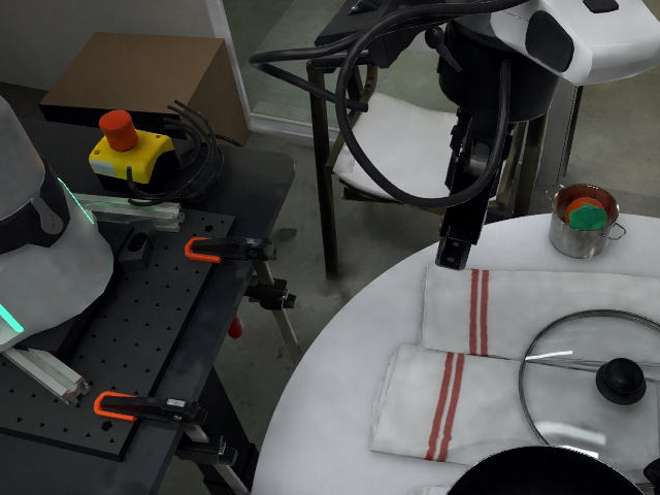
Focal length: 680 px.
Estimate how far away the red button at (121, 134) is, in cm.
81.0
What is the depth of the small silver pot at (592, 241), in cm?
101.5
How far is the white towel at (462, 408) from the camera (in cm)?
85.4
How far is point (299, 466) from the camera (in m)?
0.83
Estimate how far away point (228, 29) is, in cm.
204.7
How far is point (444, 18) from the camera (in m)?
0.32
